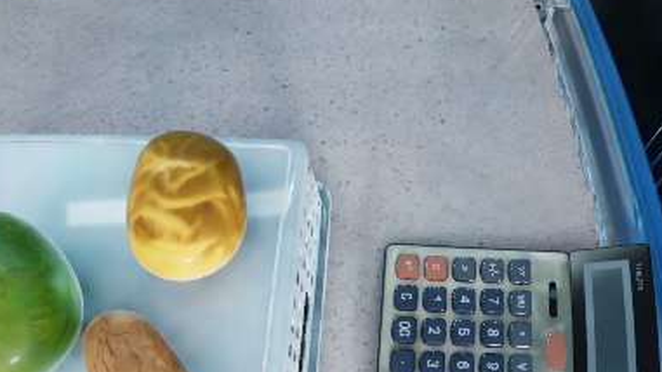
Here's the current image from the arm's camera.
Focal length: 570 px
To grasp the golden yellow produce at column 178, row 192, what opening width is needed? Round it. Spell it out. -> six centimetres
